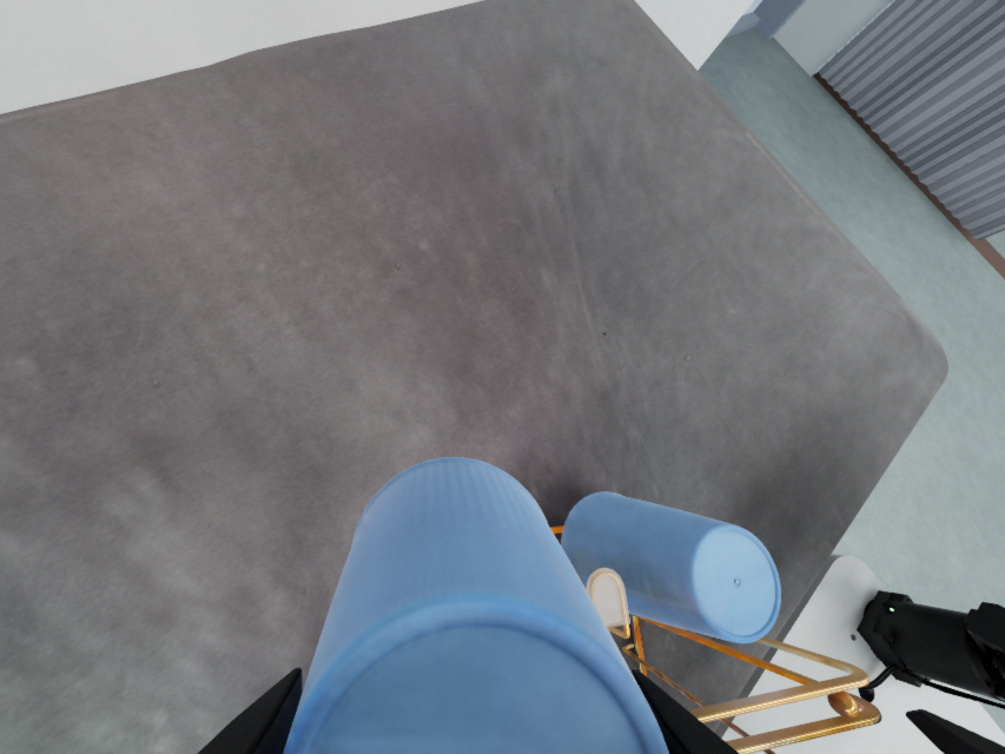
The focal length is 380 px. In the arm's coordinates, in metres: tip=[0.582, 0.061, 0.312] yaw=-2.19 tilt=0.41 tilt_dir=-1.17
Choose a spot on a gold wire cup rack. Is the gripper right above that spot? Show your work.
Gold wire cup rack: at (601, 592)
Going straight down, the gripper lands at: (382, 542)
Offset right in the picture ≈ 0.096 m
Offset up in the picture ≈ -0.009 m
Picture right, in the arm's axes = (cos(yaw), sin(yaw)) = (cos(-2.19), sin(-2.19)) = (-0.580, -0.814)
Picture up, in the arm's axes = (-sin(yaw), cos(yaw)) = (0.814, -0.580)
Move = offset right × picture right + offset up × picture up = 0.096 × (-0.580, -0.814) + (-0.009) × (0.814, -0.580) = (-0.063, -0.073) m
New position = tip + move = (0.582, 0.061) + (-0.063, -0.073) = (0.519, -0.012) m
Distance to move = √((-0.063)² + (-0.073)²) = 0.096 m
Lined up (within 0.02 m)? 0.096 ≥ 0.02, so no
